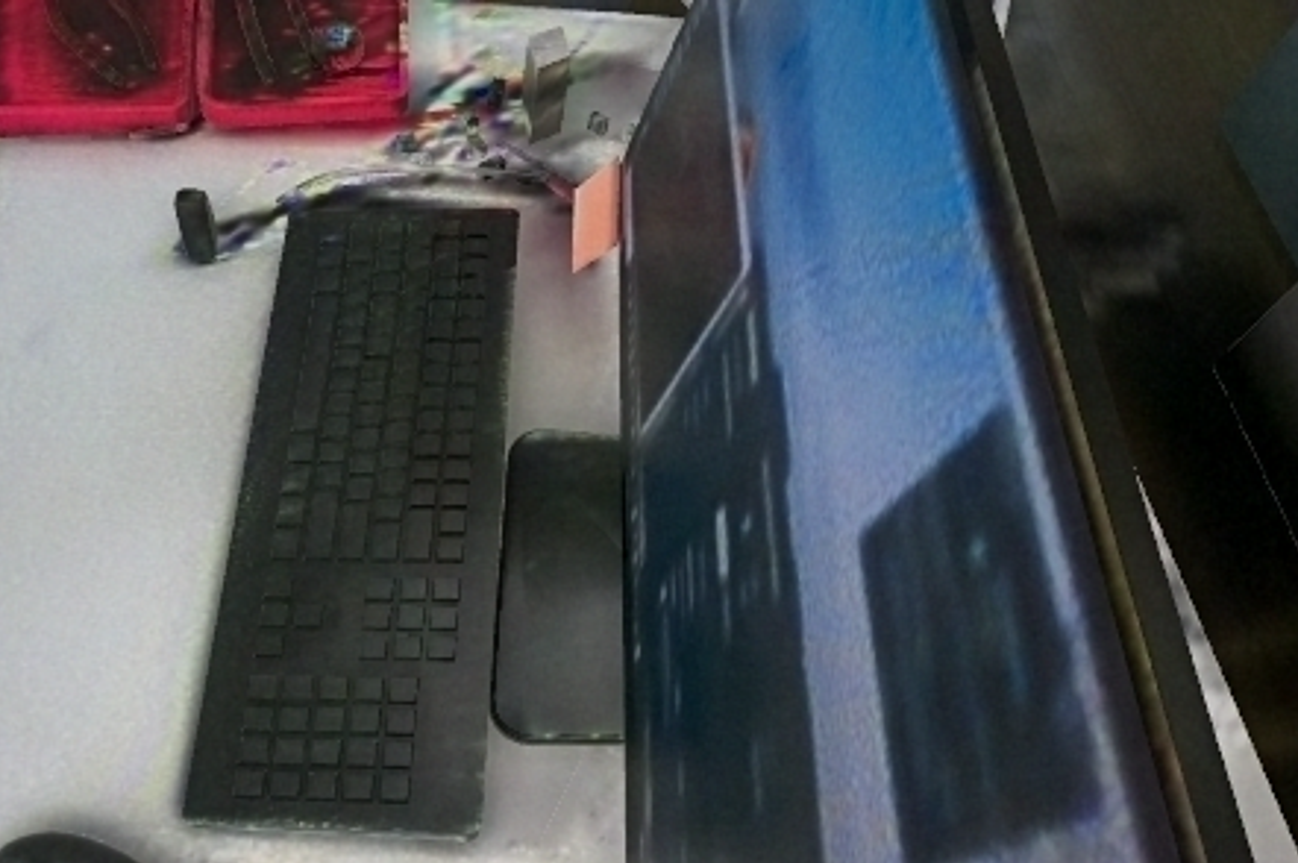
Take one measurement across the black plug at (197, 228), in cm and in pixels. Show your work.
True size ≈ 4.7 cm
Endpoints: (188, 188), (205, 257)
Apparent size = √((205 − 188)² + (257 − 188)²) = 71 px
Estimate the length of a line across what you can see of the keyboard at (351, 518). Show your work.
True size ≈ 15.6 cm
Endpoints: (235, 511), (498, 527)
Apparent size = √((498 − 235)² + (527 − 511)²) = 263 px
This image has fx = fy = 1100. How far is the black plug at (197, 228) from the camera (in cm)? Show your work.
Depth = focal length × true size ÷ apparent size = 1100 × 4.7 ÷ 71 = 72.8 cm
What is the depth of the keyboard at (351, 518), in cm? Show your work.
Depth = focal length × true size ÷ apparent size = 1100 × 15.6 ÷ 263 = 65.2 cm
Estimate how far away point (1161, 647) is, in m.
0.23
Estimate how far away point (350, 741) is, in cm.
58.4
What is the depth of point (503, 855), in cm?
58.5
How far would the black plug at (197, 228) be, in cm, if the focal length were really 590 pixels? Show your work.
Depth = focal length × true size ÷ apparent size = 590 × 4.7 ÷ 71 = 39.1 cm
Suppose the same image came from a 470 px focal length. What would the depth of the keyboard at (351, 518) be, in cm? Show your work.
Depth = focal length × true size ÷ apparent size = 470 × 15.6 ÷ 263 = 27.9 cm
